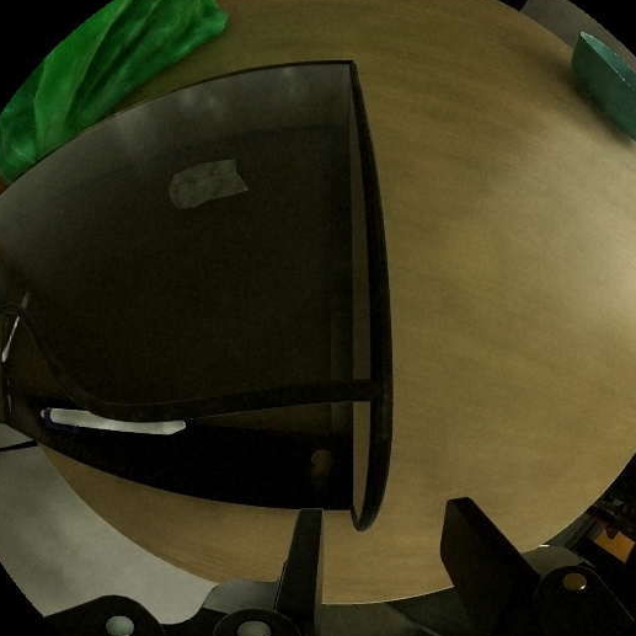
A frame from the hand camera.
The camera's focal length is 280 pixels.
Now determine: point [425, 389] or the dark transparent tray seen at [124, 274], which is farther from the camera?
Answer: Point [425, 389].
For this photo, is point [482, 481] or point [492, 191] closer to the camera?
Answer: Point [482, 481].
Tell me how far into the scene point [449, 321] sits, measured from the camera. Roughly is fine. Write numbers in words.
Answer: Thirteen centimetres.
